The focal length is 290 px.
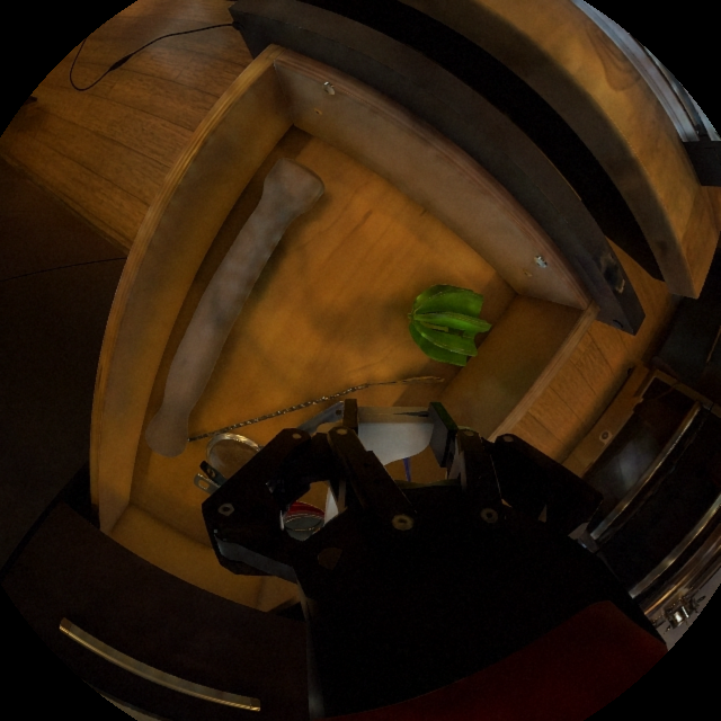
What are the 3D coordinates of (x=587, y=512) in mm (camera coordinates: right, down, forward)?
(80, 54, 71)

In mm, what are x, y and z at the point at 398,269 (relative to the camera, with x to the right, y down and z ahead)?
(30, -72, 223)

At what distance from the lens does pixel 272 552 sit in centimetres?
6.5

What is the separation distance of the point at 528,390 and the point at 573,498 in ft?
0.34

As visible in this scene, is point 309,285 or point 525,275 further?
point 309,285

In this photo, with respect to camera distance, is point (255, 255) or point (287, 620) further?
point (287, 620)

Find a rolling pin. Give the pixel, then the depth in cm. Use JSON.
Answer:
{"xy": [274, 213], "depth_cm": 17.1}

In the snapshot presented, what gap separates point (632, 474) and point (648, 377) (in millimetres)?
419

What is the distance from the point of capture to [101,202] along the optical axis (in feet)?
2.07

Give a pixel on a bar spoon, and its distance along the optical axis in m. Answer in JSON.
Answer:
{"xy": [355, 389], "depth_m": 0.253}

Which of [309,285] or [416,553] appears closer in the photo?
[416,553]

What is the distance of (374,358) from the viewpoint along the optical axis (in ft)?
0.82

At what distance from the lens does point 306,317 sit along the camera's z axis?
9.15 inches

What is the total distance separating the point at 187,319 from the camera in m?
0.23

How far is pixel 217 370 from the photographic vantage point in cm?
24.4

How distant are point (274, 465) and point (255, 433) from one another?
196 millimetres

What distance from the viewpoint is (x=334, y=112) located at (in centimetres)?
12.7

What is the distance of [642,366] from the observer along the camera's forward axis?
2.800 ft

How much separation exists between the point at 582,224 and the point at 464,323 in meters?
0.10
